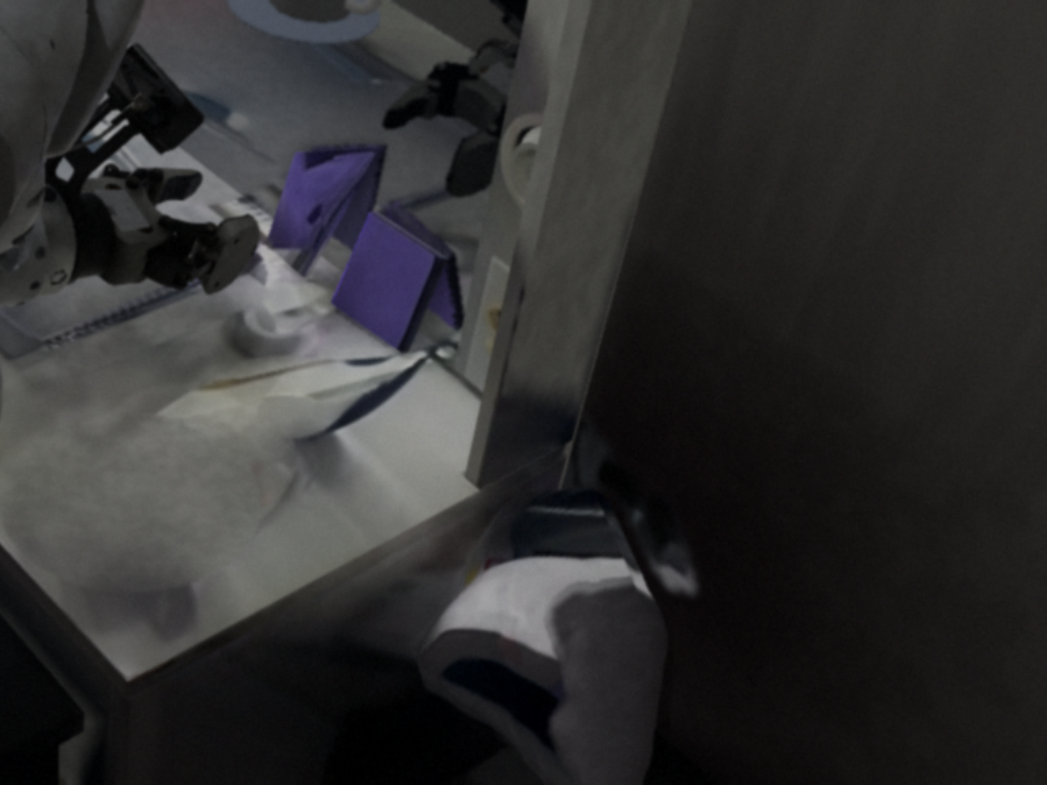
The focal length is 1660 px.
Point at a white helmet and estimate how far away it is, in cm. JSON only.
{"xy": [533, 582], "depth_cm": 108.3}
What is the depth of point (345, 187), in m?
1.22
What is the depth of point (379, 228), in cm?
120.1
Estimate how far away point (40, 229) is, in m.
1.04
